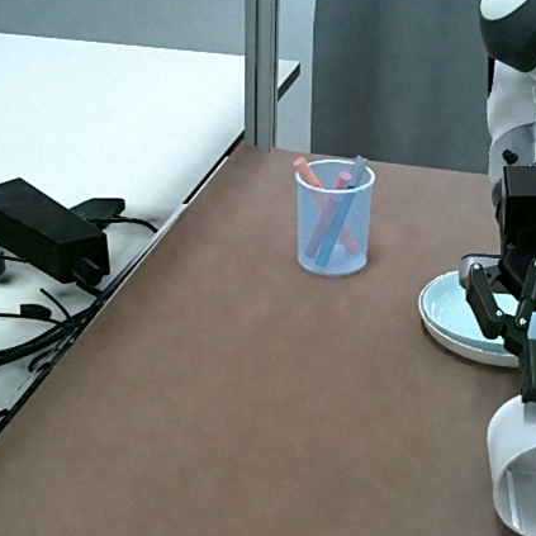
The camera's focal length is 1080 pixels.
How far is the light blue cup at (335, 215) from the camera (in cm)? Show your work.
Physical size ~ 14.1 cm
Edges: (335, 159), (335, 276)
Size in pixels = 276 - 159 = 117 px
Distance from the camera = focal length * physical size / size in pixels = 1080 * 14.1 / 117 = 130.2 cm
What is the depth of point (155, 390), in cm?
106.7
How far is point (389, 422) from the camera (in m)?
1.02
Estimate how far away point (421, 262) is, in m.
1.30
